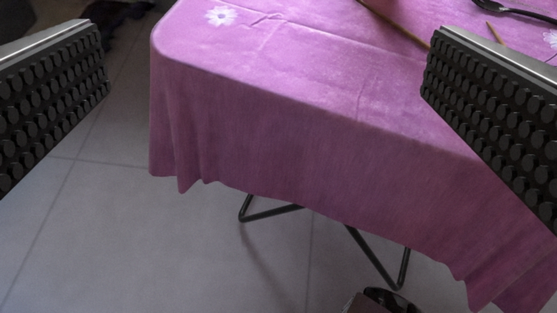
The gap between the jaw tips and the spot at pixel <468, 172> is about 383mm.
The gap between the jaw tips and the spot at pixel <363, 102> is about 354mm.
The gap between the jaw tips and the spot at pixel <316, 103> is about 336mm.
